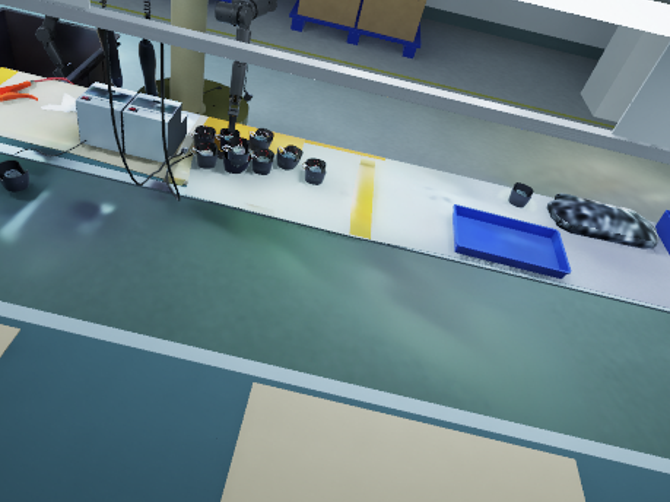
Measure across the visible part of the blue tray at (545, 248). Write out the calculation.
Real size ≈ 35.5 cm
Opposite edges: (452, 227), (566, 256)
Size in the image = √((566 - 452)² + (256 - 227)²) = 118 px
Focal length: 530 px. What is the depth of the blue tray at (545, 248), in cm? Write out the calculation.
Depth = focal length × real size / size in the image = 530 × 35.5 / 118 = 159.4 cm
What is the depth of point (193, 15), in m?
2.259
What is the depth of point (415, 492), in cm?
100.2
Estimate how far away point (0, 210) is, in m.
1.366
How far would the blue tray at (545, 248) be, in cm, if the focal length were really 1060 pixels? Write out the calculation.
Depth = focal length × real size / size in the image = 1060 × 35.5 / 118 = 318.9 cm
